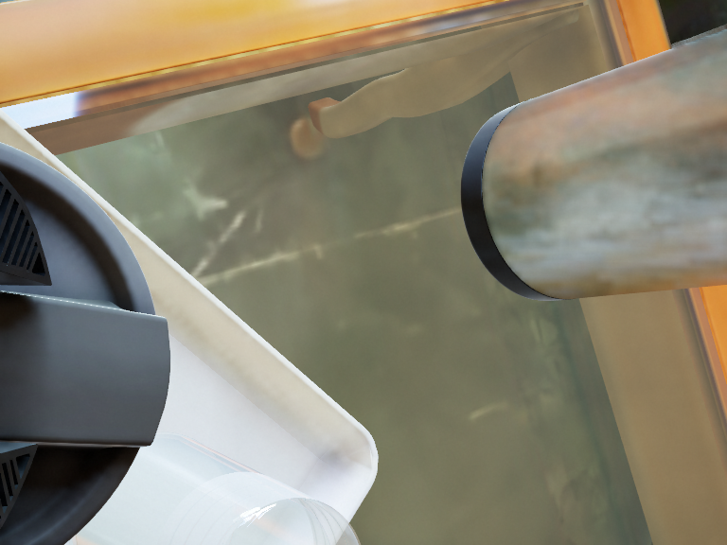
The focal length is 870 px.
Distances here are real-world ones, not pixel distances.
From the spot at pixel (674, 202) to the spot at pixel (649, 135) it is 3 centimeters.
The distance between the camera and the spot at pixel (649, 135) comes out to 34 centimeters.
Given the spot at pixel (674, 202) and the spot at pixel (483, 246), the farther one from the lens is the spot at pixel (483, 246).
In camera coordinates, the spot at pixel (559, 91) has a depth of 42 centimeters.
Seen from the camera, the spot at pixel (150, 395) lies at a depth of 19 centimeters.
